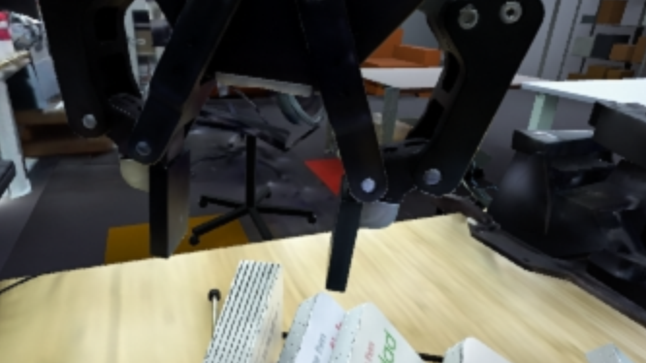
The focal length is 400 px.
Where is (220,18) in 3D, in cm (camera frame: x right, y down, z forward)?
(-2.8, -4.4, 10.2)

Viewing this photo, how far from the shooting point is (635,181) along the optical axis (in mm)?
371

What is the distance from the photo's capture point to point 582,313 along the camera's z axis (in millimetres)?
356

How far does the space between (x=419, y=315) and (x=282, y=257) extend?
132 millimetres

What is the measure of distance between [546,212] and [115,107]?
399 mm

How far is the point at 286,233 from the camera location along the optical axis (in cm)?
187.1

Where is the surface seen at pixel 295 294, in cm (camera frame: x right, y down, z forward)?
(-2.6, 9.3, 34.0)

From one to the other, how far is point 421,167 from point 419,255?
307mm

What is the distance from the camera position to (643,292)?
13.99 inches

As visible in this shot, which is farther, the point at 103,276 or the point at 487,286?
the point at 487,286

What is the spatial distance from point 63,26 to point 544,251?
43.8 centimetres

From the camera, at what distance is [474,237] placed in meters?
0.452

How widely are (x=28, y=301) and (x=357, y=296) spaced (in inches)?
10.38

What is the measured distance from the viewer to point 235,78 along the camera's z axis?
0.116 m

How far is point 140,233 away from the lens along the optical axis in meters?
1.752

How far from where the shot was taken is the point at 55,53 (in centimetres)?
11.1

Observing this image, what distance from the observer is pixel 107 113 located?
0.395 ft

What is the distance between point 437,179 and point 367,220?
0.087 feet

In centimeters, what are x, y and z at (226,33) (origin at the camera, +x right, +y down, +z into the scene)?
(-2.9, -4.2, 11.0)
